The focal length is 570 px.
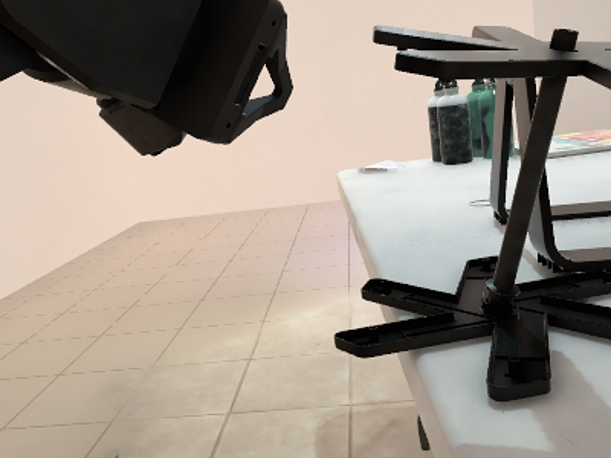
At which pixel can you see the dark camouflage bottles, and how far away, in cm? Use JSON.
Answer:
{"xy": [449, 133], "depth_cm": 134.4}

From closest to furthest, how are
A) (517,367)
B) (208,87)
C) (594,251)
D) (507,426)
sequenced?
1. (208,87)
2. (507,426)
3. (517,367)
4. (594,251)

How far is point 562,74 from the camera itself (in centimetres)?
32.8

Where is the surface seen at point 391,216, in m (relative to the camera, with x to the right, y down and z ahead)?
(0.132, -0.022, 0.881)

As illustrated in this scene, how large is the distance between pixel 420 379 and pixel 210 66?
10.12 inches

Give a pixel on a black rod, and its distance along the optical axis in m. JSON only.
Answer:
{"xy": [498, 296], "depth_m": 0.443}

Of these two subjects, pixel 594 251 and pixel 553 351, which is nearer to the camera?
pixel 553 351

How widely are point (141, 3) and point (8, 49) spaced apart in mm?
44

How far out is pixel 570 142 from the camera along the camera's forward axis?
1.37m

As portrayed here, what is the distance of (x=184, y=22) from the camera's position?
20.2 centimetres

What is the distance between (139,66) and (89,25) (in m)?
0.03

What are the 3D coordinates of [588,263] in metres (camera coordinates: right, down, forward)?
(0.251, 0.029, 0.515)

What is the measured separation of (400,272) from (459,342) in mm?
183

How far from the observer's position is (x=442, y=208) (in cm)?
88.9

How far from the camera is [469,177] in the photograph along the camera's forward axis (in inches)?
45.16

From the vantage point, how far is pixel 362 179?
132.4 centimetres

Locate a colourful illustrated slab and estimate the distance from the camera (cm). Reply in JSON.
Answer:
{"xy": [594, 142], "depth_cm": 131.6}

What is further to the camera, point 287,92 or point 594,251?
point 594,251

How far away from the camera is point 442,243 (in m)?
0.69

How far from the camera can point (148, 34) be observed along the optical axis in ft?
0.63
